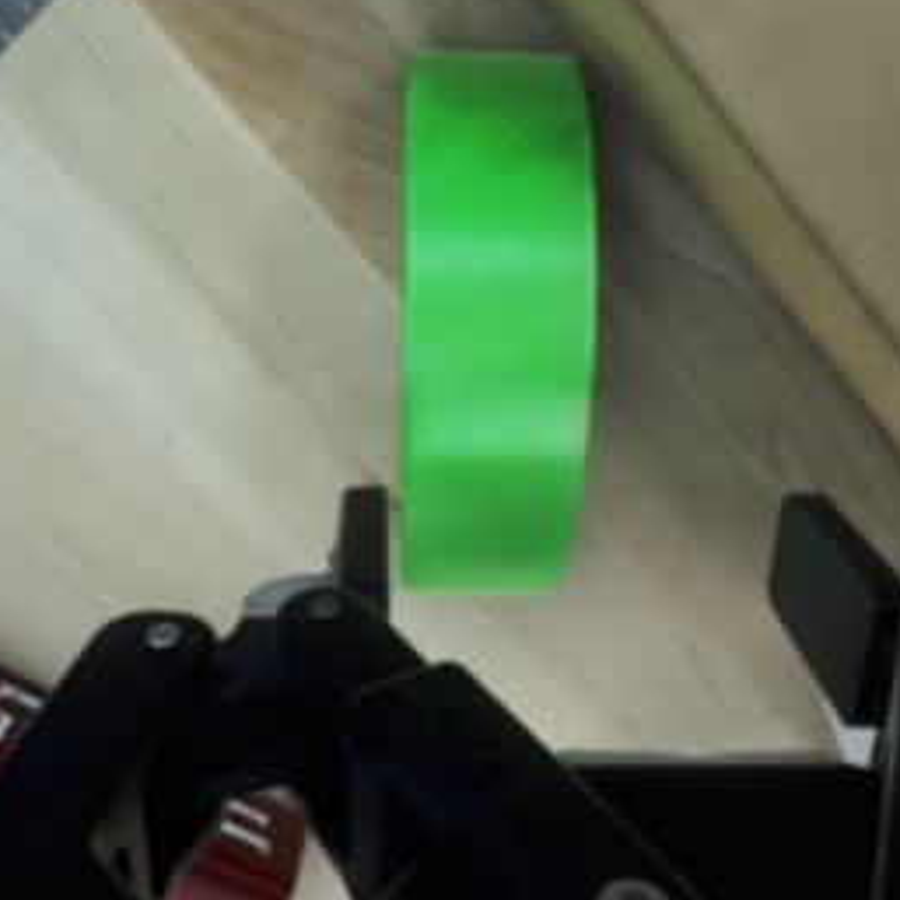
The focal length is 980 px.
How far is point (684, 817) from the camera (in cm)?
9.2
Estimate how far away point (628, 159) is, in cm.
25.6
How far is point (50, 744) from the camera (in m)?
0.094
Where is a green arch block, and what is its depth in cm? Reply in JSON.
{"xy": [495, 306], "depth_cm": 20.2}
